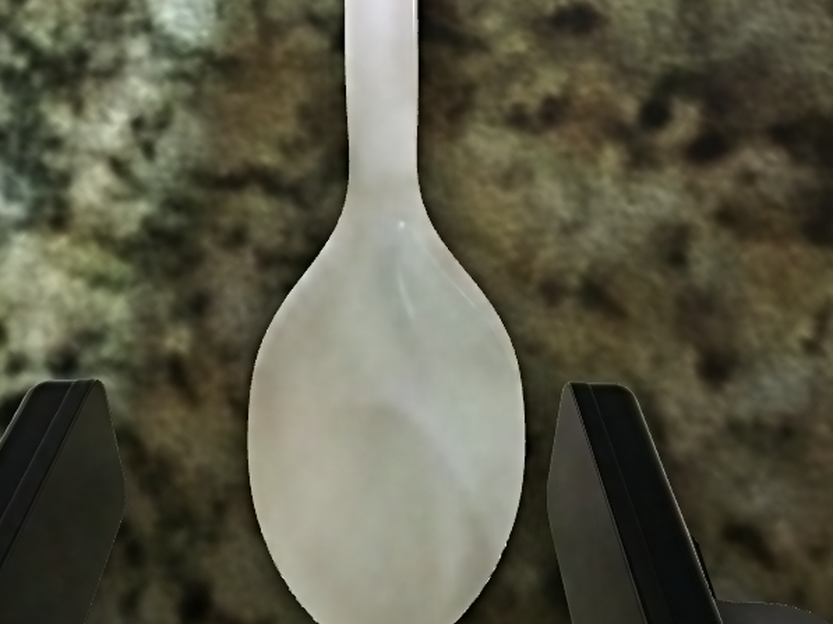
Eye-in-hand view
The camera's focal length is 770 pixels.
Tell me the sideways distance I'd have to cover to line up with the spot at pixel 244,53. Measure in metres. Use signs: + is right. -0.017
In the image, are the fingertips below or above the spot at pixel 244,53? below
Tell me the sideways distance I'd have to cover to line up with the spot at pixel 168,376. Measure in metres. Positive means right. -0.026
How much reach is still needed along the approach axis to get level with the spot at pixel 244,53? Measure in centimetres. 4.8
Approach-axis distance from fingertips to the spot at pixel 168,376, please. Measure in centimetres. 1.4
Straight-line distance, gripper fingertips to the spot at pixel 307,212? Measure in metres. 0.034
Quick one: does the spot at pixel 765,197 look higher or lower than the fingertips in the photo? higher
